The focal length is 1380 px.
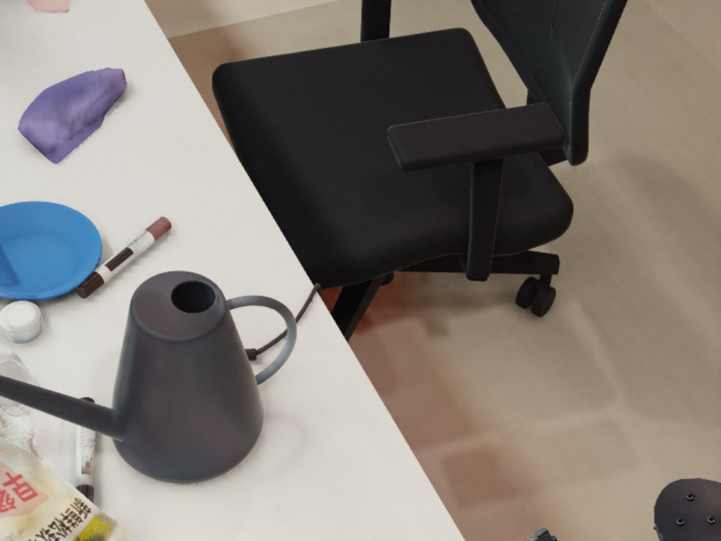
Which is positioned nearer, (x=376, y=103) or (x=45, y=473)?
(x=45, y=473)

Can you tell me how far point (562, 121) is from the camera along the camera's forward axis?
2144 millimetres

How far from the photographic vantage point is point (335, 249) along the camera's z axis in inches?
80.86

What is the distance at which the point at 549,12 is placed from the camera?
213.1 cm

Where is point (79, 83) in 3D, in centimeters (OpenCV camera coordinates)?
(-34.4, -22.9, 168.9)

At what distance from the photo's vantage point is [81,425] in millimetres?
1263

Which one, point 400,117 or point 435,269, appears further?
point 435,269

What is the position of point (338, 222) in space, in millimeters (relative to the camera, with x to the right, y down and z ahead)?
(-33, -73, 2091)

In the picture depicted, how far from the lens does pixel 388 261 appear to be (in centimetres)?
207.4

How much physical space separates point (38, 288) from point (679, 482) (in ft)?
2.472

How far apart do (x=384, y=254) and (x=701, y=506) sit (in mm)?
1096

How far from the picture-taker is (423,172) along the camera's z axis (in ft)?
7.085

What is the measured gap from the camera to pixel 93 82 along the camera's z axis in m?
1.696

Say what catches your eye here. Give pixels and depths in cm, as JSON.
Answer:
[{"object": "chair", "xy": [358, 178], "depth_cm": 215.0}, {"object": "marker", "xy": [155, 231], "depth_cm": 153.3}, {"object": "watering can", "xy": [198, 396], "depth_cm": 124.9}, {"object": "white cap", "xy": [26, 325], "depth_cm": 141.9}, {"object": "purple cloth", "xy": [75, 116], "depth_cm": 167.0}]

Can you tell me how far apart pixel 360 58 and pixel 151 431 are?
122.5cm

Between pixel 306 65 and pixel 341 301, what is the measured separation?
0.405 metres

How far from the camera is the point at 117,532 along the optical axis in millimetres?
1182

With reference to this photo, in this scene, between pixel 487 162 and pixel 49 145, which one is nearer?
pixel 49 145
